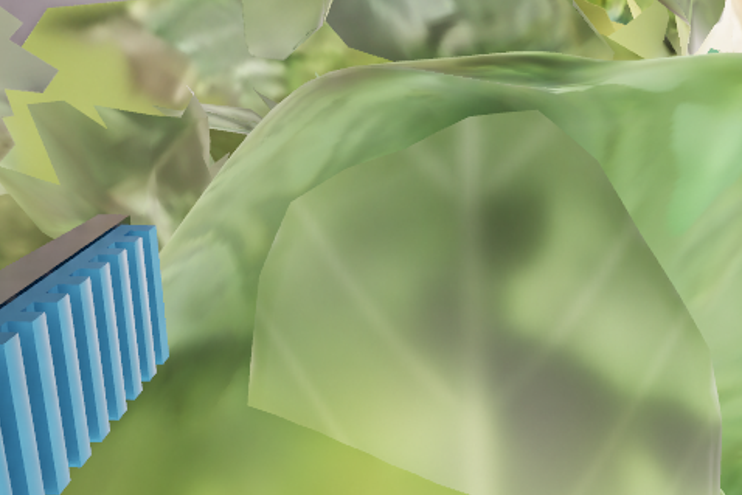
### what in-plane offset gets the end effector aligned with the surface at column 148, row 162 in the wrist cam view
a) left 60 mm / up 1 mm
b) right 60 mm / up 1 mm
a) left 60 mm / up 1 mm

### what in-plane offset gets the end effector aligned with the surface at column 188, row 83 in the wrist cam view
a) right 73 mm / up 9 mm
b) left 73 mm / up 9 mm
b) left 73 mm / up 9 mm

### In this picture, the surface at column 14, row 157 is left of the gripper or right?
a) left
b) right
a) left

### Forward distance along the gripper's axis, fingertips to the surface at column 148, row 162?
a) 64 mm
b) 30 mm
a) 64 mm

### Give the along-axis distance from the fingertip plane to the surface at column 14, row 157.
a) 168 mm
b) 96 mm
b) 96 mm

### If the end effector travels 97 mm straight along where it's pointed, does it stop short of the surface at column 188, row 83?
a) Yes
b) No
a) Yes

